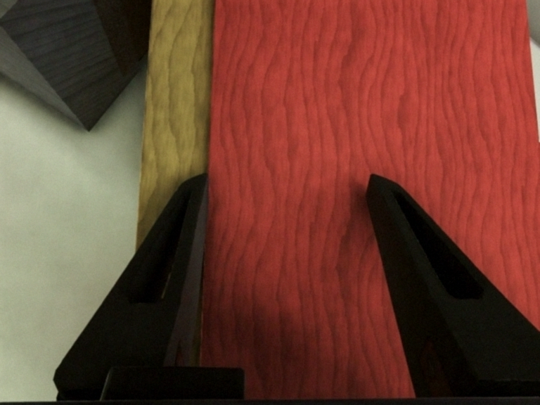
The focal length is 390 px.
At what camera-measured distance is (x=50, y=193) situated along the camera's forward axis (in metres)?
0.20

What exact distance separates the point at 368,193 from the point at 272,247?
35 millimetres

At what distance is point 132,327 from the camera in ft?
0.23

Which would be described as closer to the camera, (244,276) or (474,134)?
(244,276)

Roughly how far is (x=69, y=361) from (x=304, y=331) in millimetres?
74

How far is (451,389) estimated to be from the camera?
7.0cm

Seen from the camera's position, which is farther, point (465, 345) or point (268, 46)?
point (268, 46)

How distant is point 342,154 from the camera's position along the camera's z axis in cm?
13.4

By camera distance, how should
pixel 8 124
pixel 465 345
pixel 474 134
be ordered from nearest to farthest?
pixel 465 345 → pixel 474 134 → pixel 8 124

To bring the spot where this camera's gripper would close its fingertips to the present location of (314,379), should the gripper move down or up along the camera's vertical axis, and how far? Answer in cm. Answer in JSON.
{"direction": "down", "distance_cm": 5.8}

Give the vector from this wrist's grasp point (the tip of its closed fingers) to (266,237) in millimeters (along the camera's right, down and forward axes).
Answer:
(-7, 15, 1)

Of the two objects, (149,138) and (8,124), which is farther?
(8,124)

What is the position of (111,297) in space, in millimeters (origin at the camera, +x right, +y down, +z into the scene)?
(-31, 18, 77)

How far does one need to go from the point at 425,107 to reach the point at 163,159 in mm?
94

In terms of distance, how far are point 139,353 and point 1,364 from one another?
0.524ft

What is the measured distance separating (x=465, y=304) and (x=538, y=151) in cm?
10.4

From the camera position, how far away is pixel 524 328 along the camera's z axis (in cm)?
7.1

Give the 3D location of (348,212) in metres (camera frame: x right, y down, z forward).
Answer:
(0.026, 0.003, 0.131)

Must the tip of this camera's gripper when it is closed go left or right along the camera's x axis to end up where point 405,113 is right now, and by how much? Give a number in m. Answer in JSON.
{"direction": "right", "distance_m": 0.042}

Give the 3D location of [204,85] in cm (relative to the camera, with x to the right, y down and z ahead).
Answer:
(-2.2, -4.0, 13.3)

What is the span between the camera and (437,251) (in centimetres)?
9.5

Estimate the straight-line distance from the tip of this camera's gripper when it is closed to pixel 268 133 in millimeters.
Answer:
21

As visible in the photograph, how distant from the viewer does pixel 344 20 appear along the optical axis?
0.14 metres

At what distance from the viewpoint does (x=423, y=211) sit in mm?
105

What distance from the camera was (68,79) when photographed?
0.16m

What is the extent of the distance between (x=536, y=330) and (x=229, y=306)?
0.256 feet

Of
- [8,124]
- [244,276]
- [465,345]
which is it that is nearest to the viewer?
[465,345]
